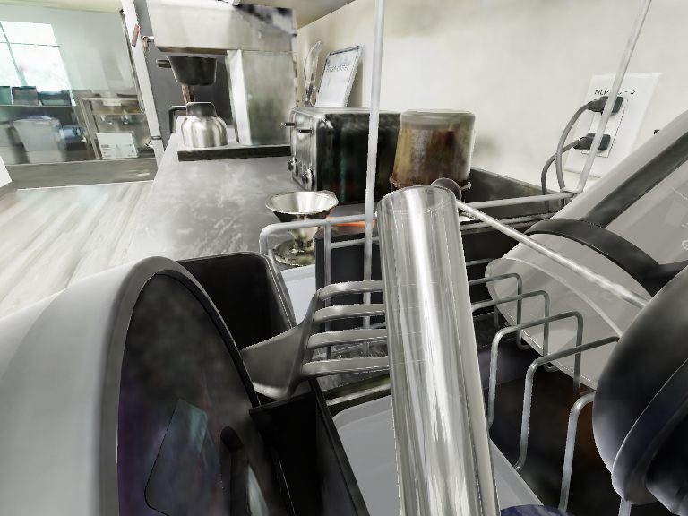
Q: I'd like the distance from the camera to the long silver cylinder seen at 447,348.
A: I'd estimate 1.4 inches.
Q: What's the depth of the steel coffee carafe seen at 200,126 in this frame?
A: Estimated at 45.3 inches.
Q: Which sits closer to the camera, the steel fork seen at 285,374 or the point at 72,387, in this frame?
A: It's the point at 72,387.
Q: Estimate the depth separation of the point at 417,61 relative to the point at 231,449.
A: 27.2 inches behind.
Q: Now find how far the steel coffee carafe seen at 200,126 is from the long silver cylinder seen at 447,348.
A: Around 51.4 inches, point to point.
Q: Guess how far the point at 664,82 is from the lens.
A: I'd say 14.5 inches.
